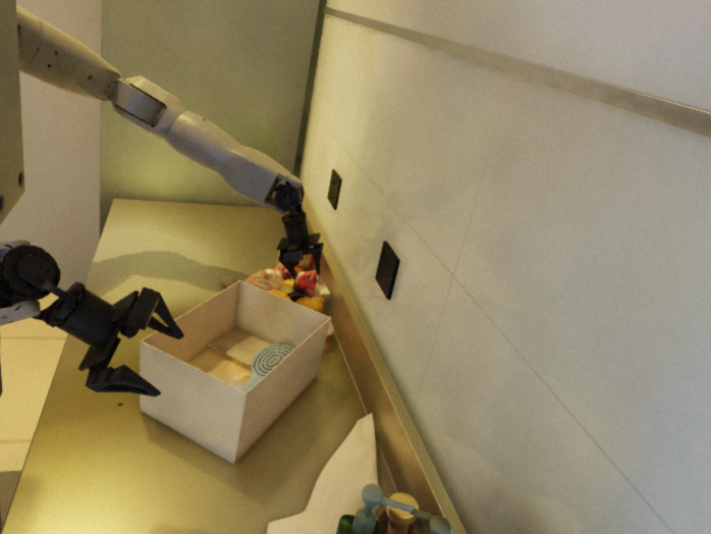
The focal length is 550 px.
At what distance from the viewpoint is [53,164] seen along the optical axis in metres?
2.404

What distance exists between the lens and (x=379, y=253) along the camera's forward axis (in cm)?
114.7

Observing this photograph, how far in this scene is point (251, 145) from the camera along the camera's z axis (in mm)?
1801

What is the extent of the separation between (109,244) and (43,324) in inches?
48.83

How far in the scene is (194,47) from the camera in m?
1.612

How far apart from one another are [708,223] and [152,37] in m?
1.563

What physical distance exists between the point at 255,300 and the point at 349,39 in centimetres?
74.5

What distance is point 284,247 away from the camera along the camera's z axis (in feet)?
4.431

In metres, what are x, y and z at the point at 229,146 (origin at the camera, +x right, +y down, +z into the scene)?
(-0.299, -0.287, 1.278)

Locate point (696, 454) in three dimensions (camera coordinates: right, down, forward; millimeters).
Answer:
(271, 148, 461)

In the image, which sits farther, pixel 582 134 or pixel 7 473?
pixel 7 473

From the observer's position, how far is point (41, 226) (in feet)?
8.270

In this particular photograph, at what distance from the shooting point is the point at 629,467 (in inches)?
20.66

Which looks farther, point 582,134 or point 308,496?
point 308,496

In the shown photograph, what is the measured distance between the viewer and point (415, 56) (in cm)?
101.4

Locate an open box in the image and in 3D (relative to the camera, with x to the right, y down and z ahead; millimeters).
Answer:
(228,339), at (-266, 150, 1147)

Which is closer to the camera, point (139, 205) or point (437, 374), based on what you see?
point (437, 374)

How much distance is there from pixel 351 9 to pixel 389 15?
12.25 inches
